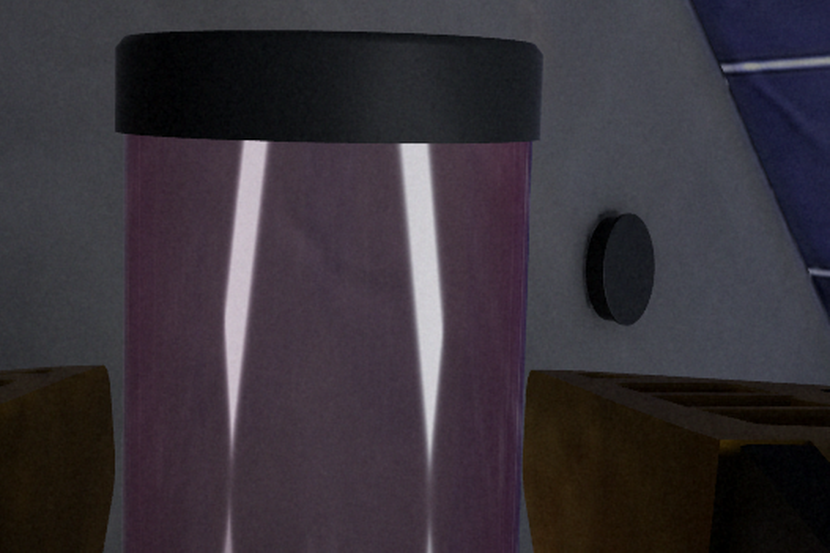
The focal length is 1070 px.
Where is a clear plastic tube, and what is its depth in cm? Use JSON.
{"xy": [394, 259], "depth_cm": 8.9}
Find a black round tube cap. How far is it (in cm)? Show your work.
Position in the image: (633, 262)
Edges: (620, 215), (620, 324)
Apparent size = 324 - 215 = 109 px
Real size ~ 4.0 cm
Distance = focal length * real size / apparent size = 1070 * 4.0 / 109 = 39.3 cm
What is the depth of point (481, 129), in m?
0.091
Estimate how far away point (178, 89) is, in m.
0.090
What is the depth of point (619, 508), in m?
0.077
